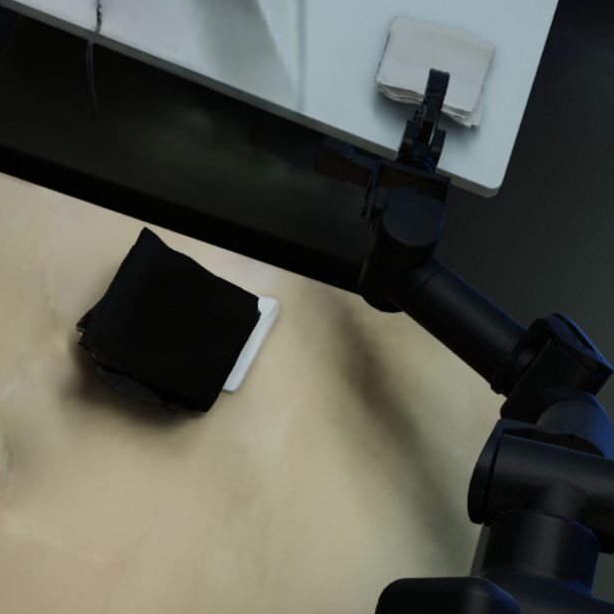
Question: hey which is further back, point (20, 48) or point (381, 206)
Answer: point (20, 48)

Question: i need the depth for the folded black towel at (142, 328)
Use centimetres. Leave out the unit.
Answer: 186

Question: Work out how far point (512, 423) is from the camera's viewpoint. Use centimetres. Leave out the unit.
Answer: 144

Question: Is point (369, 500) less than 500 cm away from where the picture was taken?
Answer: yep

